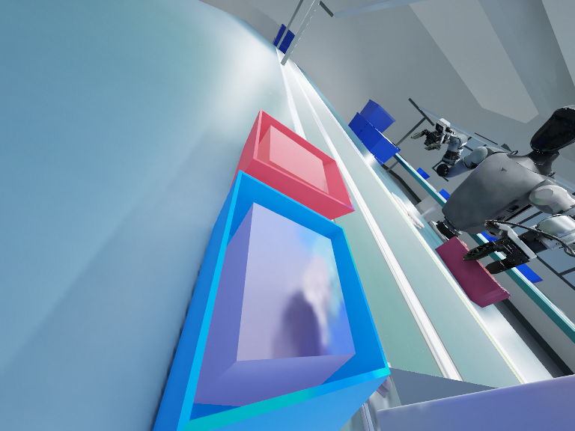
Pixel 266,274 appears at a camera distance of 0.117 m.
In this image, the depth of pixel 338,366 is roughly 0.118 m.
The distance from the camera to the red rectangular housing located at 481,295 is 0.499 m.
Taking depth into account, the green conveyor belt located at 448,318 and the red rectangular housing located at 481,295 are 0.220 m apart.
